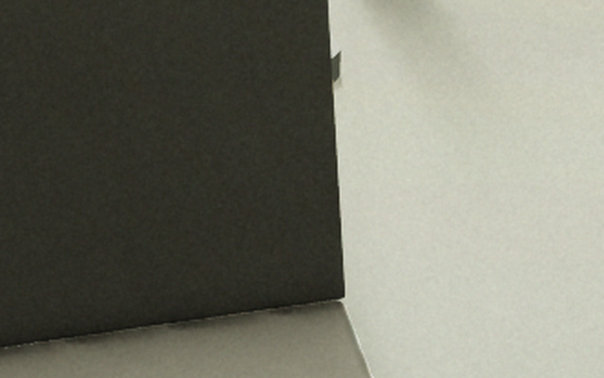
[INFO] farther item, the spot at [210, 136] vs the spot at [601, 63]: spot at [601, 63]
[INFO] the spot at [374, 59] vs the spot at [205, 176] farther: spot at [374, 59]
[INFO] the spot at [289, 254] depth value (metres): 1.37
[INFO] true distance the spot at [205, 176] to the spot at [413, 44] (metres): 0.25
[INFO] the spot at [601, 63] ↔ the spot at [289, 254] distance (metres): 0.25
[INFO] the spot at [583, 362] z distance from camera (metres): 1.38
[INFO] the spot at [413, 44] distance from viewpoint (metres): 1.57
